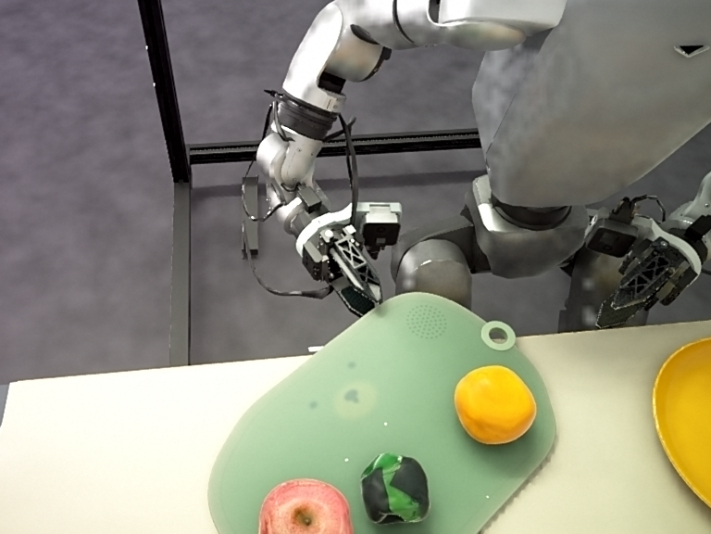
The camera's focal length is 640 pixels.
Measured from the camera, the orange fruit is 53 centimeters away.
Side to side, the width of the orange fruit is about 6 centimeters.
